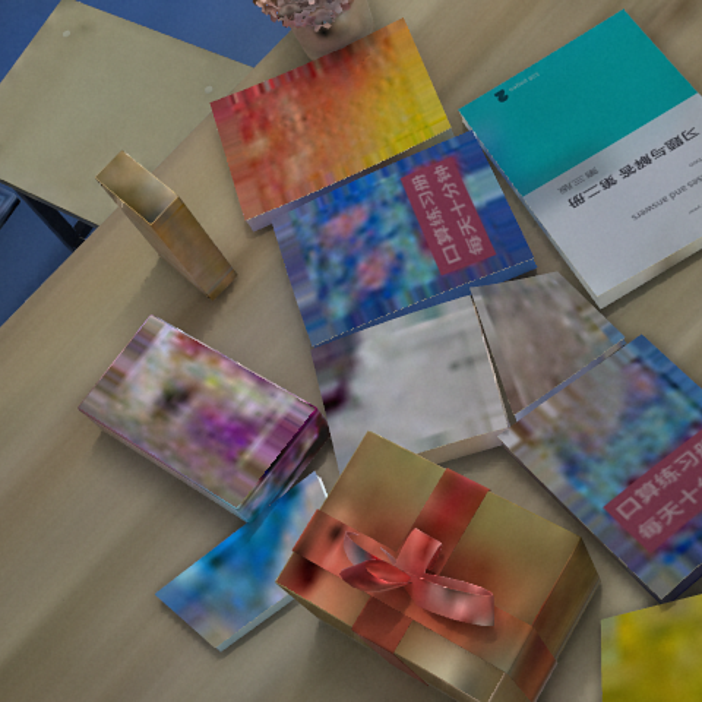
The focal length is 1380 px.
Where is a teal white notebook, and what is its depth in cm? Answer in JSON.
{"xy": [595, 142], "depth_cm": 128.7}
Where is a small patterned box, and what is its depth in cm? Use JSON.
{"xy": [234, 417], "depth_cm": 124.2}
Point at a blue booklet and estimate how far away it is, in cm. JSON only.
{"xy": [410, 261], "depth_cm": 128.2}
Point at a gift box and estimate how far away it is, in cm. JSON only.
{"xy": [467, 625], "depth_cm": 103.0}
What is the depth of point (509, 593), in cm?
103.2
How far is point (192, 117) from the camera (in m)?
1.836
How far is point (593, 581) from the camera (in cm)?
111.0
